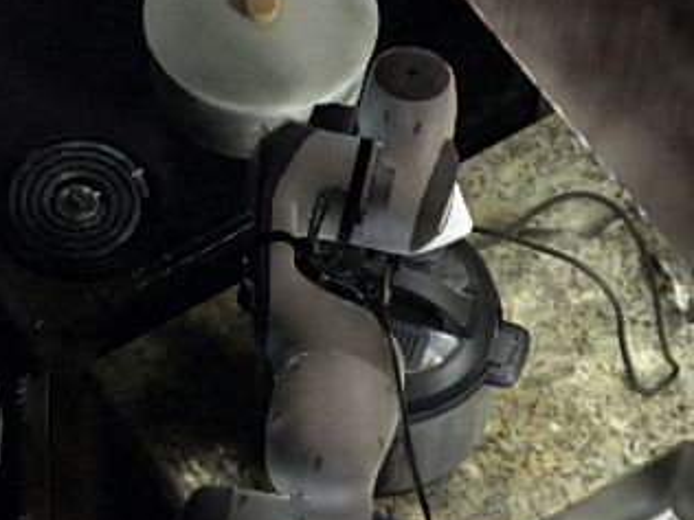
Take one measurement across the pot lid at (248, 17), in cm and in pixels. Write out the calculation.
Actual size ≈ 24.3 cm
Edges: (143, 17), (377, 17)
Apparent size = 377 - 143 = 234 px
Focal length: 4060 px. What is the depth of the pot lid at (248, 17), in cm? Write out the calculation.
Depth = focal length × actual size / apparent size = 4060 × 24.3 / 234 = 421.6 cm
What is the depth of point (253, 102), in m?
4.171
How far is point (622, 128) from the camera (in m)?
3.571
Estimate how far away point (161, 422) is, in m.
4.180
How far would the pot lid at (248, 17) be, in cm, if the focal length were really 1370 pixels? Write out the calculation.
Depth = focal length × actual size / apparent size = 1370 × 24.3 / 234 = 142.3 cm
